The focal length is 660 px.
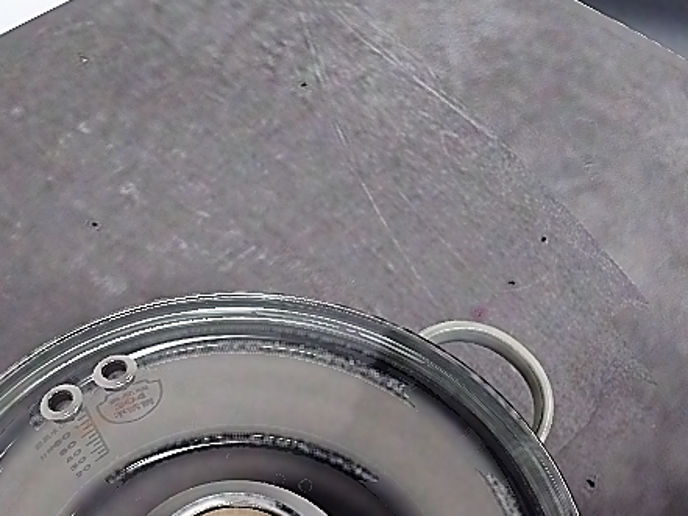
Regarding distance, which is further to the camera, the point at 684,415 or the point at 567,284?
the point at 567,284

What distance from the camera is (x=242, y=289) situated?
16.56 inches

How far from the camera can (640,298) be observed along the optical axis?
0.449m

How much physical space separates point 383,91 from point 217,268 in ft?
0.764

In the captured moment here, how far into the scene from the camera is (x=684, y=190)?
52.5cm

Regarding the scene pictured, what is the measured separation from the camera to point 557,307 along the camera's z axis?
43.7cm

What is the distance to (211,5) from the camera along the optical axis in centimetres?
62.4

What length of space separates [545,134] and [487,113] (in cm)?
5.4

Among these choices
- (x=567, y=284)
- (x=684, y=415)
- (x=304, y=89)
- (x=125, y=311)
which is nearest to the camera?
(x=125, y=311)

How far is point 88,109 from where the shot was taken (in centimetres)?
51.1

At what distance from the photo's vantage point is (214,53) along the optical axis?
0.572 metres

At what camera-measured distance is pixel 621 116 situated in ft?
1.897

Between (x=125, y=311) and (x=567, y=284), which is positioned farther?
(x=567, y=284)

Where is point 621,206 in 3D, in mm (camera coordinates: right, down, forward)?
(226, -38, 504)

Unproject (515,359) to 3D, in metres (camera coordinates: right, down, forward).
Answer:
(0.073, 0.043, 0.273)

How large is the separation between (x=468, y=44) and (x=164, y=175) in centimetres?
33.2

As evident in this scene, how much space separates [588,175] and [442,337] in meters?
0.310

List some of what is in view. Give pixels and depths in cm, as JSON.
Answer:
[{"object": "pale grey-green pot", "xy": [523, 356], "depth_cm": 26.9}]
